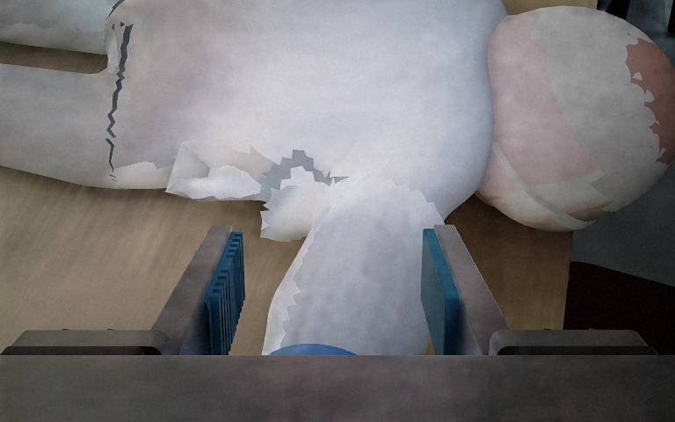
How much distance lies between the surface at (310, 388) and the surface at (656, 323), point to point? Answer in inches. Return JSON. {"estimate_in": 36.0}
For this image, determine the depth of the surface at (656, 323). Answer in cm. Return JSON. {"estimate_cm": 92.3}
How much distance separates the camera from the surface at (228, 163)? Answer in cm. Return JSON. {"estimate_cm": 37.9}
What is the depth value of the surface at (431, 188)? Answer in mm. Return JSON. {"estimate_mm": 356}
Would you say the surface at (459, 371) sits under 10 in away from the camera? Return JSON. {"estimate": true}
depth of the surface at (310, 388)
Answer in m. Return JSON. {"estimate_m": 0.108}
